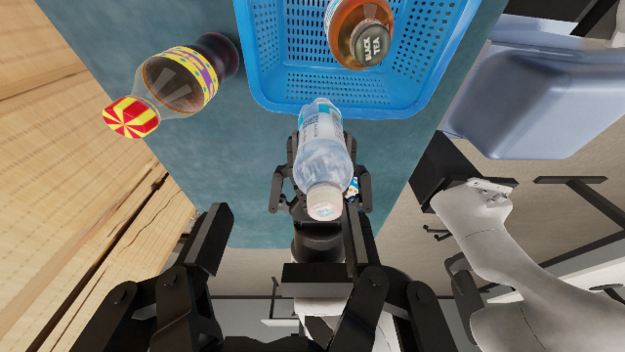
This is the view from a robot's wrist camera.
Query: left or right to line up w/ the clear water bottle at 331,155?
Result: right
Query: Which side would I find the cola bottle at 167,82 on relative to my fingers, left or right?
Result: left
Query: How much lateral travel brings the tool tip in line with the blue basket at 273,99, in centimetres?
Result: 4.2 to the left
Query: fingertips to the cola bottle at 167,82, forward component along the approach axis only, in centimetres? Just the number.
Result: 11.8
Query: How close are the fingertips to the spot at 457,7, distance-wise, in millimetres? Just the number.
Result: 293
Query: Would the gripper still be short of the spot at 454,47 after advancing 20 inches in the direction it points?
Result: no
